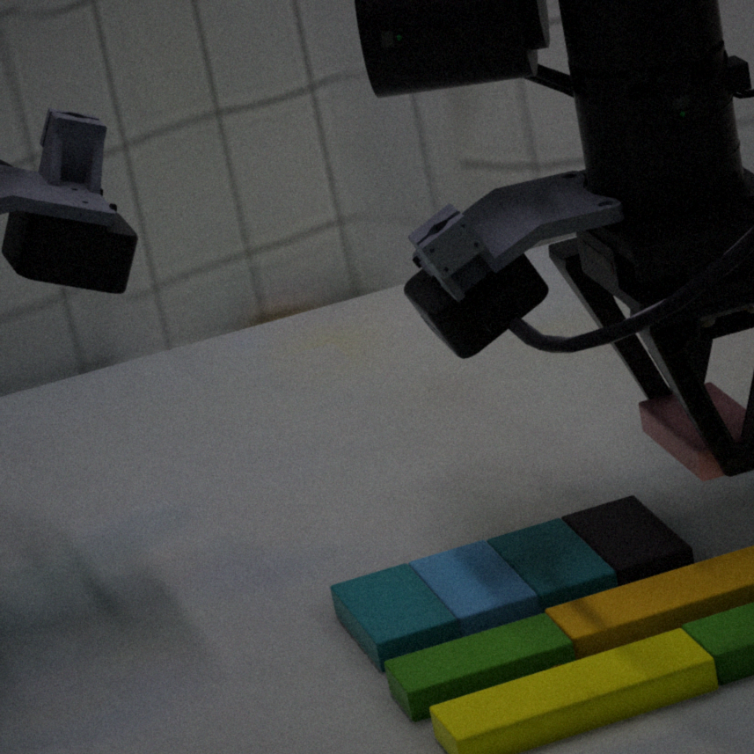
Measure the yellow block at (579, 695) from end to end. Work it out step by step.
Physical size: about 9.9 cm
Edge pixels: (438, 741), (709, 654)
Size in the image = sqrt((709 - 438)^2 + (741 - 654)^2) = 285 px
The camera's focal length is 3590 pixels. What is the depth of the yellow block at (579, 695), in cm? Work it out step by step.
Distance from the camera = focal length * physical size / size in the image = 3590 * 9.9 / 285 = 124.7 cm
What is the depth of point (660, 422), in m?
1.358
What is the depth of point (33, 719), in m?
1.328
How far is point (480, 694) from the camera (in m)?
1.249
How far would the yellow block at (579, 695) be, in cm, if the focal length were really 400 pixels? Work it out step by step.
Distance from the camera = focal length * physical size / size in the image = 400 * 9.9 / 285 = 13.9 cm
